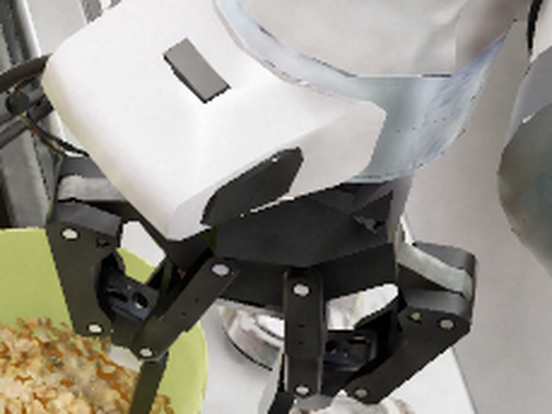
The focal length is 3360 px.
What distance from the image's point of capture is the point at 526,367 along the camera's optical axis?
236.9 centimetres

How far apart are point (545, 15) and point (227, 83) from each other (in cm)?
10.0

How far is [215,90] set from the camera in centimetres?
92.1

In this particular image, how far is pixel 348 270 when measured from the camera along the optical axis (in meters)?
1.034

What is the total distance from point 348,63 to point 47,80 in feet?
0.284

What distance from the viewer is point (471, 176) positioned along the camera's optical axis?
2479 millimetres

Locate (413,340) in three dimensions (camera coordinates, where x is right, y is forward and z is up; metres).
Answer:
(0.043, 1.051, -0.042)

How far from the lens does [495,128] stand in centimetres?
251.0

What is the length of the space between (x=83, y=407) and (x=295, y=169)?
0.797 ft

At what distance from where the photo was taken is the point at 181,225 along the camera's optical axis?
0.916 meters

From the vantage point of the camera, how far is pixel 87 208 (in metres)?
1.031

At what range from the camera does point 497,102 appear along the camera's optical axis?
2527mm

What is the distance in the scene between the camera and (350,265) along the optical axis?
3.386 ft

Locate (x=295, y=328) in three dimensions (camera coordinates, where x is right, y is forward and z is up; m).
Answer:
(0.006, 1.047, -0.038)

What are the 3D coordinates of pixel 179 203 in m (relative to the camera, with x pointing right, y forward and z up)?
(-0.026, 0.909, 0.001)
